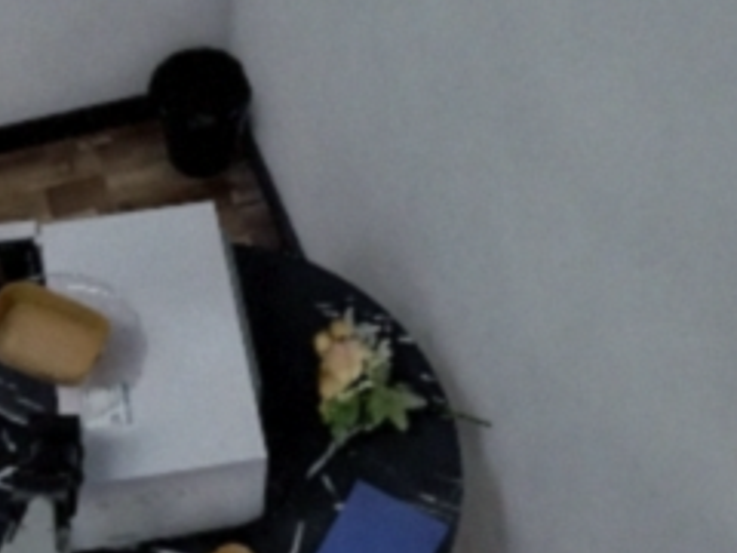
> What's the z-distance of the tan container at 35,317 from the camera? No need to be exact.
1.5 metres
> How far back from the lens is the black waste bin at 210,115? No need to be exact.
3.0 metres
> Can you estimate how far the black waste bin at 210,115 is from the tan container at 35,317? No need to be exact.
1.6 metres
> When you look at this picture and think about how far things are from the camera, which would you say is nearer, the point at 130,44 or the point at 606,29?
The point at 606,29
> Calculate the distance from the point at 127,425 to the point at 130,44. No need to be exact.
1.5 metres
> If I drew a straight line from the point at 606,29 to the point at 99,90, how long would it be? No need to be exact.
1.9 metres
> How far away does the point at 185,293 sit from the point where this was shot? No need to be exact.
1.6 metres
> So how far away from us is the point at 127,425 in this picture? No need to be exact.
1.5 metres
